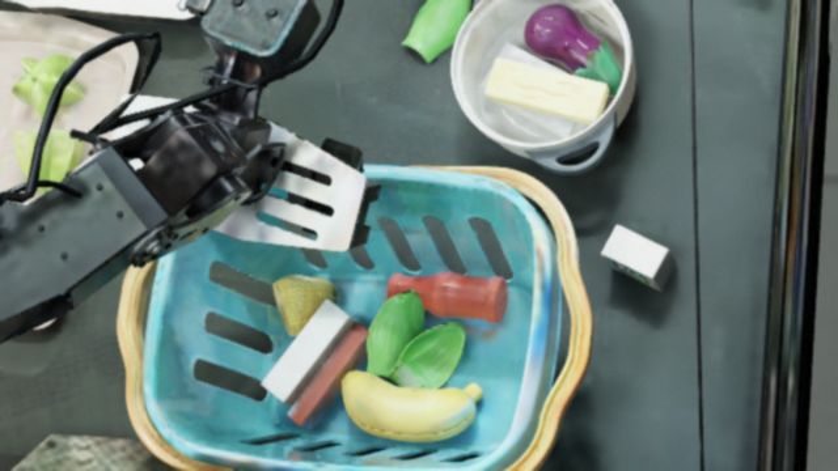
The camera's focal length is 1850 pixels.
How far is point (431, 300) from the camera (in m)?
1.18
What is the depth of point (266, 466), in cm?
107.0
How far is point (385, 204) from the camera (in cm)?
112.6
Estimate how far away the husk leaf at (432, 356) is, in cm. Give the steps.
Physical size ≈ 3.5 cm
Opposite edges: (410, 341), (454, 371)
Size in the image = √((454 − 410)² + (371 − 341)²) = 53 px
Depth = focal length × physical size ÷ size in the image = 1850 × 3.5 ÷ 53 = 122.2 cm
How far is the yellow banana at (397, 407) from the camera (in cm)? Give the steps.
Physical size ≈ 8.4 cm
Opposite edges: (344, 401), (475, 416)
Size in the image = √((475 − 344)² + (416 − 401)²) = 132 px
Depth = focal length × physical size ÷ size in the image = 1850 × 8.4 ÷ 132 = 117.7 cm
